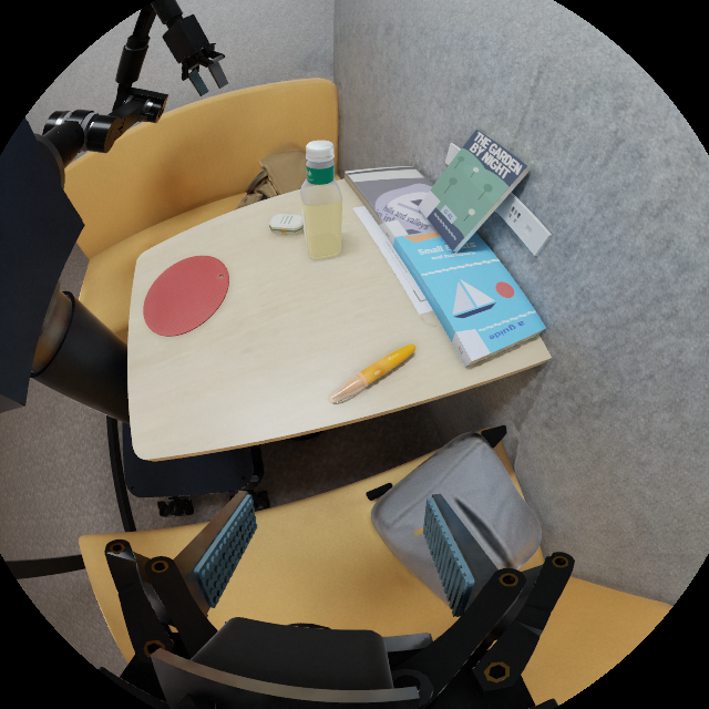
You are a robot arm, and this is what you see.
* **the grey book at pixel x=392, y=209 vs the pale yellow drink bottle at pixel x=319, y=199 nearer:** pale yellow drink bottle
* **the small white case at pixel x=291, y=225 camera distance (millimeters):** 474
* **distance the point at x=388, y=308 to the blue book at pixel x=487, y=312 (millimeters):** 164
